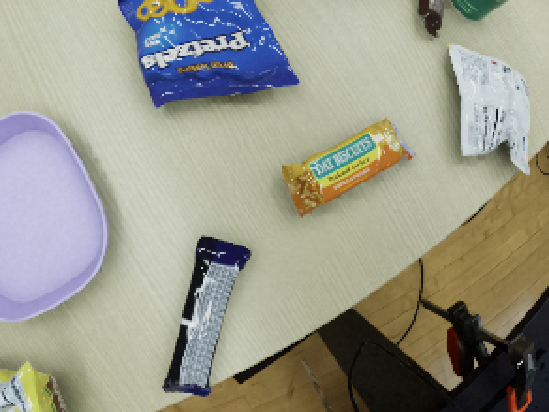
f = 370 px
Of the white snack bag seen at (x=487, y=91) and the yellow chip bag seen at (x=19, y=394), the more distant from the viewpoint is the white snack bag.
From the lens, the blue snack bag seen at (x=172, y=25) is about 274 mm away.
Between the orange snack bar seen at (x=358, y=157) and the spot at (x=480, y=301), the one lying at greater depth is the spot at (x=480, y=301).
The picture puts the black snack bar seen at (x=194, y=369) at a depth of 308 mm.
